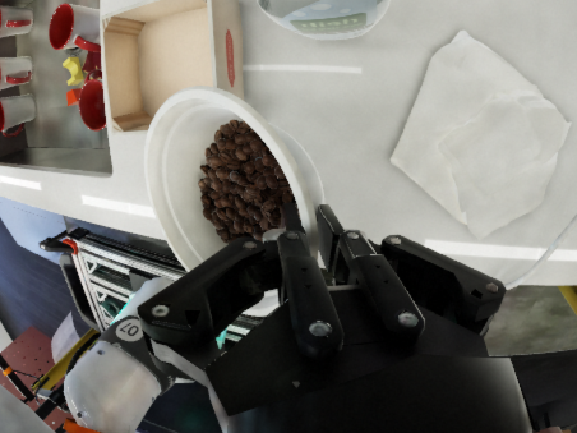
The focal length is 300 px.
* **range to the white napkins @ (x=465, y=142) (centimeters):** 25.1
* **more distant: the red white mug @ (x=17, y=15) or the spot at pixel (x=412, y=165):** red white mug @ (x=17, y=15)
* **camera range to the spot at pixel (x=290, y=358) (centimeters):** 7.2
* **the spot at pixel (x=29, y=123) z distance from camera (centimeters):** 58.9
* **lens-to-spot at pixel (x=81, y=37) distance (centimeters):** 36.0
* **the spot at pixel (x=377, y=105)/the spot at pixel (x=170, y=178) farther from lens:** spot at pixel (x=377, y=105)
* **measured depth of the spot at pixel (x=124, y=414) (centimeters):** 26.0
